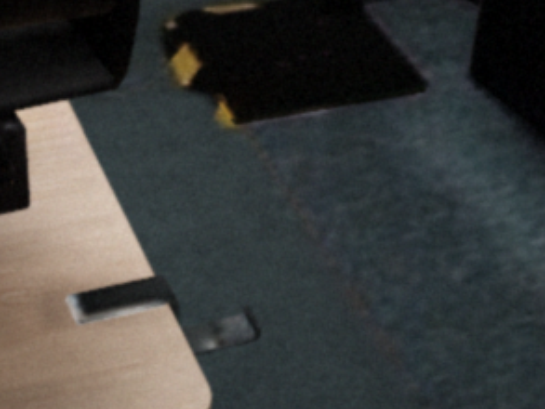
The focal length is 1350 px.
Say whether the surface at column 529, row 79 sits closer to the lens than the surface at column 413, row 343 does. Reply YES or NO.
NO.
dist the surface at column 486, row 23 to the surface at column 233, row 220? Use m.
The distance separating the surface at column 486, row 23 and the surface at column 233, row 220 is roughly 0.51 metres.
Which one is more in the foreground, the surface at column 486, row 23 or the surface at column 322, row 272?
Between the surface at column 486, row 23 and the surface at column 322, row 272, the one closer to the camera is the surface at column 322, row 272.
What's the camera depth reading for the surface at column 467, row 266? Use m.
The camera's distance to the surface at column 467, row 266 comes out to 1.67 metres.
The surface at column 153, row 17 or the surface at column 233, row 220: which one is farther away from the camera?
Looking at the surface at column 153, row 17 and the surface at column 233, row 220, the one further back is the surface at column 153, row 17.
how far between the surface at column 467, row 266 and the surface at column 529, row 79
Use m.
The surface at column 467, row 266 and the surface at column 529, row 79 sit about 0.35 metres from each other.
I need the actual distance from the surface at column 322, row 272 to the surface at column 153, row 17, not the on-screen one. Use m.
A straight line from the surface at column 322, row 272 to the surface at column 153, row 17 would be 0.70 metres long.
